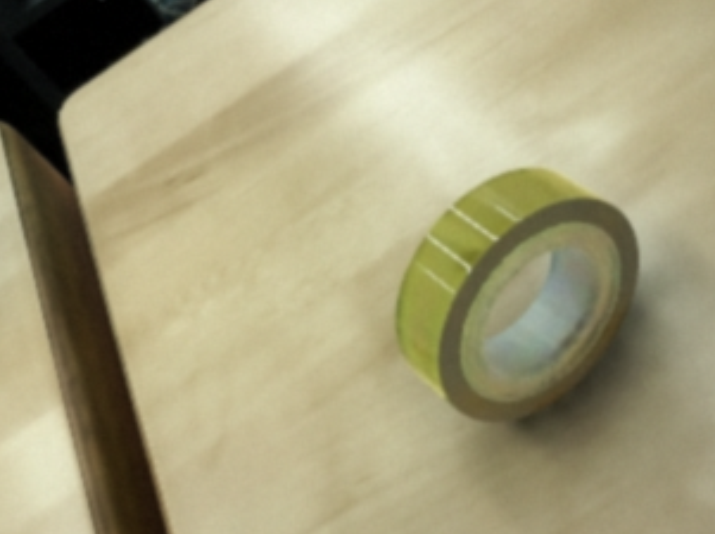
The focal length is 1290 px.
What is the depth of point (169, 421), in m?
0.291
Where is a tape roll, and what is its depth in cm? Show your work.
Position in the image: (578, 229)
Edges: (445, 398), (586, 187)
Size in the image = √((586 − 445)² + (398 − 187)²) = 254 px
True size ≈ 4.4 cm
Distance from the camera = focal length × true size ÷ size in the image = 1290 × 4.4 ÷ 254 = 22.3 cm
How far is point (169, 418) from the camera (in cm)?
29.1
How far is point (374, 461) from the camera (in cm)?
25.6
